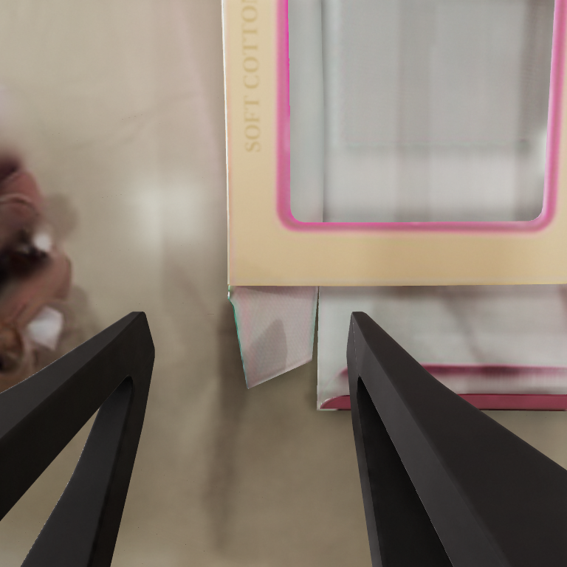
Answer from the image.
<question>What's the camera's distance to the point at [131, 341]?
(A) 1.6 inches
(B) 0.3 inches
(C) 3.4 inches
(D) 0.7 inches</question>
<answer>(C) 3.4 inches</answer>
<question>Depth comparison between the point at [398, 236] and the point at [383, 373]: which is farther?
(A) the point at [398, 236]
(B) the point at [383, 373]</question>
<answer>(A) the point at [398, 236]</answer>
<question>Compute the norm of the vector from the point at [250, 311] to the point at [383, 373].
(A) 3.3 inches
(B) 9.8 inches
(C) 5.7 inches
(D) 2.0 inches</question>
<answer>(D) 2.0 inches</answer>
